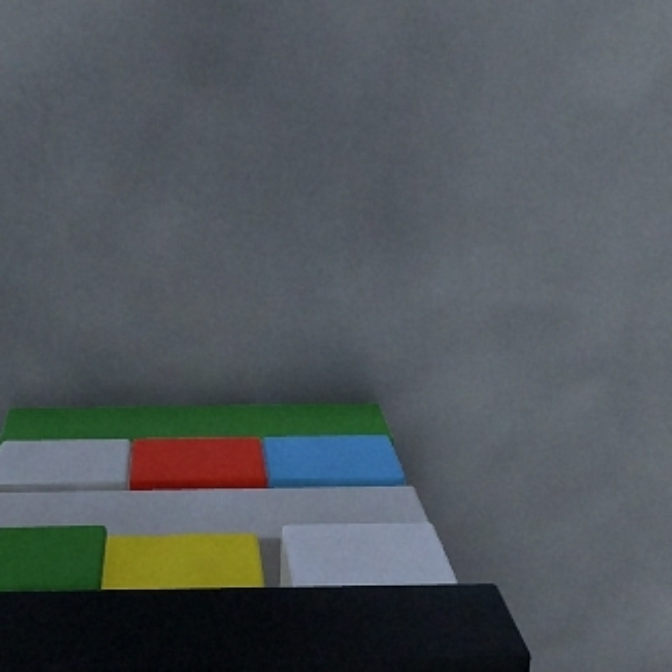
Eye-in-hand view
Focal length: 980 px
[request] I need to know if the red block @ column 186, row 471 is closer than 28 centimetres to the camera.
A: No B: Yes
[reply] B
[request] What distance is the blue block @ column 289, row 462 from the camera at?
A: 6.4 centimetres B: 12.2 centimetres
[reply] B
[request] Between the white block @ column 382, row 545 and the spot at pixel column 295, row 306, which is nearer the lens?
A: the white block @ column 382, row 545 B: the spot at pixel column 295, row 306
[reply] A
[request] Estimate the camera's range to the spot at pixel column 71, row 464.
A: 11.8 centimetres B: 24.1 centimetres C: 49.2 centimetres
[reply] A
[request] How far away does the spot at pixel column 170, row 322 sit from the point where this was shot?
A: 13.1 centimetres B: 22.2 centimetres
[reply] A
